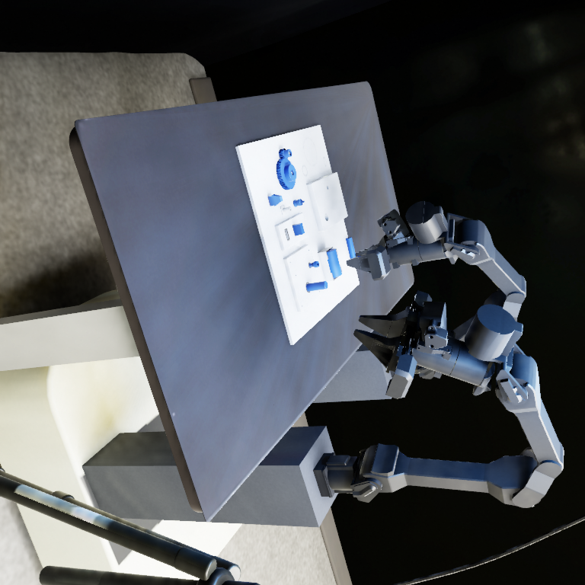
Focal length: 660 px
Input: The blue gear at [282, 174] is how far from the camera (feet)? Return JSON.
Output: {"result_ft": 4.2}
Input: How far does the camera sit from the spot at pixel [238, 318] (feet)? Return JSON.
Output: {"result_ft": 3.7}
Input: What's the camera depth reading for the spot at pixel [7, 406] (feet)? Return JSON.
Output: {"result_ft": 5.0}
